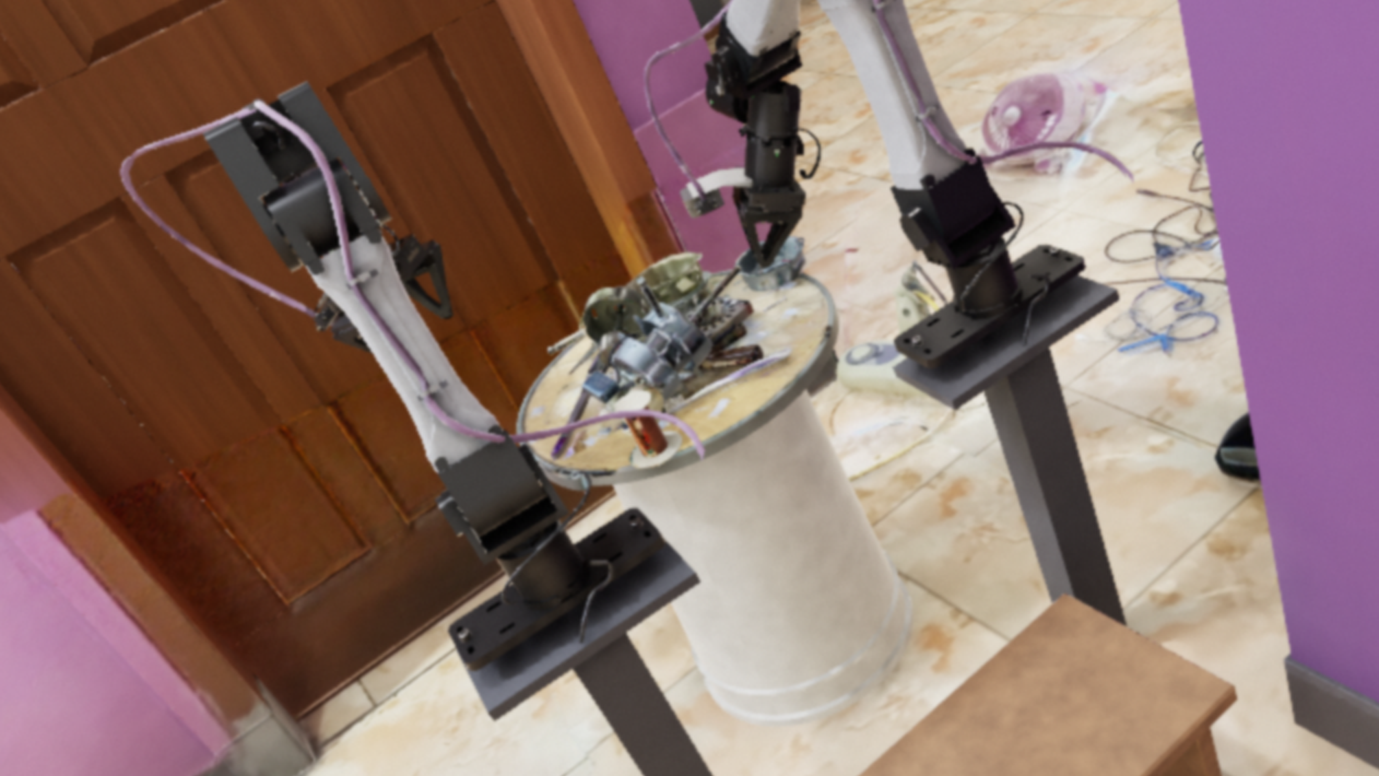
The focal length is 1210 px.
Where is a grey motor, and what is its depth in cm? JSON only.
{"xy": [671, 351], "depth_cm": 128.5}
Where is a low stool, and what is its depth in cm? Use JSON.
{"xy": [1011, 732], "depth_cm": 111.8}
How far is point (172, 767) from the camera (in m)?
1.685
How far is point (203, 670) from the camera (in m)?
1.660
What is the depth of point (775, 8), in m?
1.176
